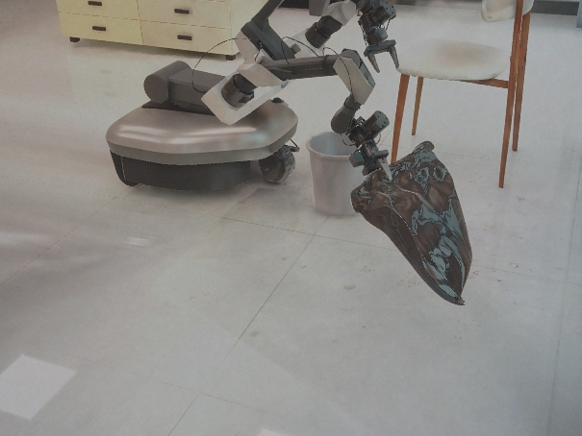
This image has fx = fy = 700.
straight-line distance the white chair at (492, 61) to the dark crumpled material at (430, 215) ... 0.86 meters
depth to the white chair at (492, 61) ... 2.52 meters
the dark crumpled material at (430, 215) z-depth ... 1.96 meters
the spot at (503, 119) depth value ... 3.19 meters
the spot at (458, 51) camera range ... 2.62 meters
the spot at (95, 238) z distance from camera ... 2.37 meters
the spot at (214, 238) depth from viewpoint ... 2.35 meters
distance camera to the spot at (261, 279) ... 2.13 meters
